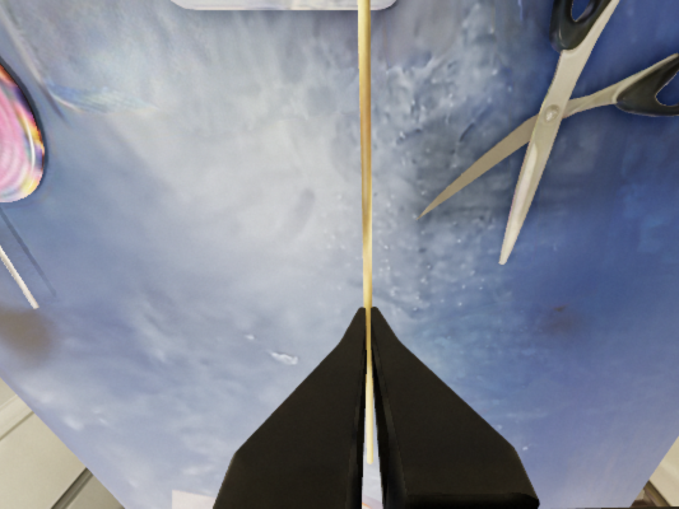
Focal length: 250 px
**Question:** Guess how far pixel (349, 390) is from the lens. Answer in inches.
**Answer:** 2.2 in

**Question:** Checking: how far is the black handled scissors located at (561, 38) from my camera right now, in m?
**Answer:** 0.147 m

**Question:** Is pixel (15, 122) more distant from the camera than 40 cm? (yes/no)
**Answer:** no

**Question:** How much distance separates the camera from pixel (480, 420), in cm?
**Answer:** 4.4 cm

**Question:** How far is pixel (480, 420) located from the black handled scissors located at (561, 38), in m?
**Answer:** 0.235 m

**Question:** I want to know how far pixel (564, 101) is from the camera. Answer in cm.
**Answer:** 16.2 cm

